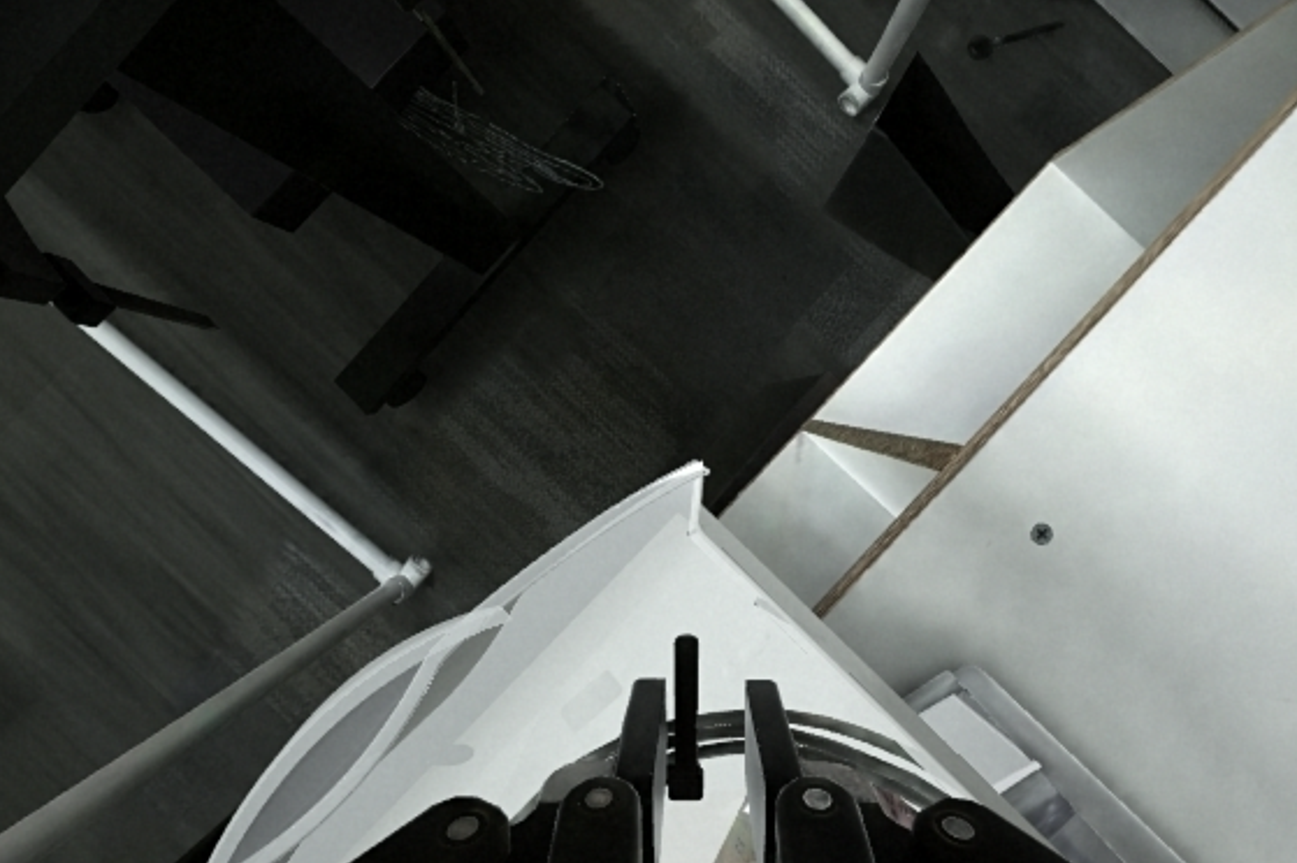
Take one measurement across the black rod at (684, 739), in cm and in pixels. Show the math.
True size ≈ 3.6 cm
Edges: (684, 633), (684, 799)
Apparent size = 799 - 633 = 166 px
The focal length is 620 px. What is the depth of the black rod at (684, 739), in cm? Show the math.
Depth = focal length * true size / apparent size = 620 * 3.6 / 166 = 13.4 cm
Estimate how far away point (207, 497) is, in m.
1.05
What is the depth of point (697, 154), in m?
1.05
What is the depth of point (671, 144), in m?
1.05
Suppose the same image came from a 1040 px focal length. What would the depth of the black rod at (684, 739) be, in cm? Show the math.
Depth = focal length * true size / apparent size = 1040 * 3.6 / 166 = 22.6 cm
